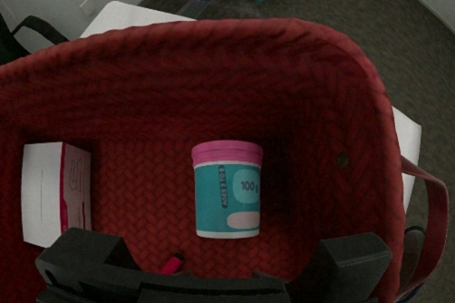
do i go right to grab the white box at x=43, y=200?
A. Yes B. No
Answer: B
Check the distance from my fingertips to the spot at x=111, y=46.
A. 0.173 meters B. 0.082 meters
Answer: A
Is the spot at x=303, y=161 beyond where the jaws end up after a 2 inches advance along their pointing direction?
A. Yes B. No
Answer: A
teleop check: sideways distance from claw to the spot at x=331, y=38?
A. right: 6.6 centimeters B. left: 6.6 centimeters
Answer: A
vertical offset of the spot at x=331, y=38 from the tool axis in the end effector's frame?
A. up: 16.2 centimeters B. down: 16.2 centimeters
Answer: A
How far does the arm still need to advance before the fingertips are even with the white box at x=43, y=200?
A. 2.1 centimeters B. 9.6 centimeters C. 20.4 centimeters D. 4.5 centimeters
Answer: D
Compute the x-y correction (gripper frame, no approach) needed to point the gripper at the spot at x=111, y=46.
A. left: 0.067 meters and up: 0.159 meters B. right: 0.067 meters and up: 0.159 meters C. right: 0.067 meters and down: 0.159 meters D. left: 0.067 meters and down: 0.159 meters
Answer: A
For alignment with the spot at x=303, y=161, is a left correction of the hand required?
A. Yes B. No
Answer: B
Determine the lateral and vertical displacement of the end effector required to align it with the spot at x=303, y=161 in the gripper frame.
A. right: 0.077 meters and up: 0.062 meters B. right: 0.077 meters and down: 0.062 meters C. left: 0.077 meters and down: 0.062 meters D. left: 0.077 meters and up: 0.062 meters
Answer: A
